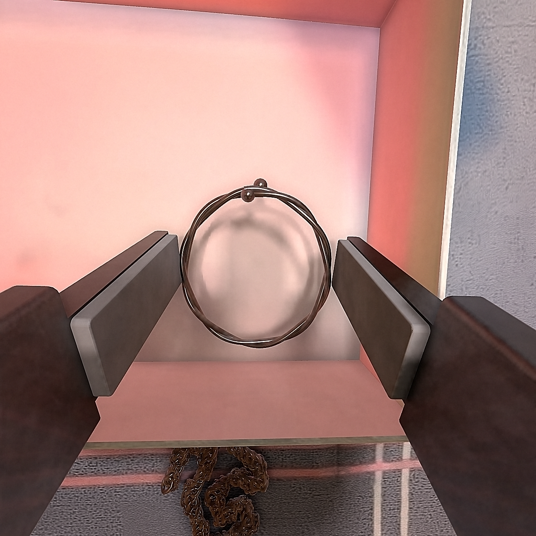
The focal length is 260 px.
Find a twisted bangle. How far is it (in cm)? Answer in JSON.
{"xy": [259, 343], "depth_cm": 9.6}
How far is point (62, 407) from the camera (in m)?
0.04
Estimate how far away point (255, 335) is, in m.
0.12
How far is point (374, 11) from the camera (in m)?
0.10
